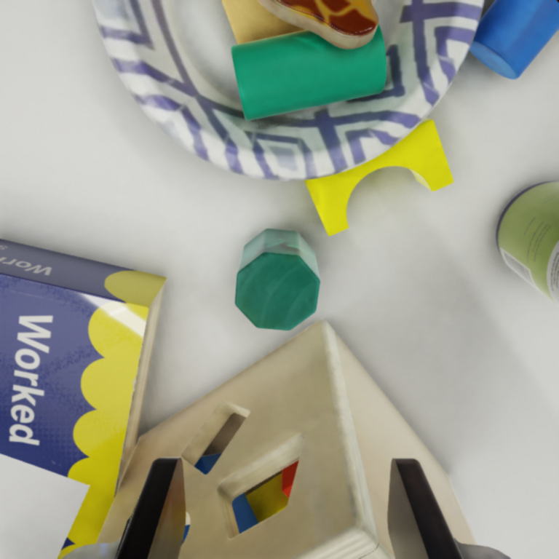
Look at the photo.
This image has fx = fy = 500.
gripper-closest of the green octagonal block at column 279, row 268 and the green block at column 268, row 92 = The green octagonal block
gripper-closest of point column 504, row 70 and point column 339, row 200 = Point column 339, row 200
TCP to point column 157, row 60 along tool axis = 108 mm
in-hand camera vertical offset from the gripper axis to point column 157, row 60 = 119 mm up
point column 157, row 60 horizontal offset from tool tip = 51 mm left
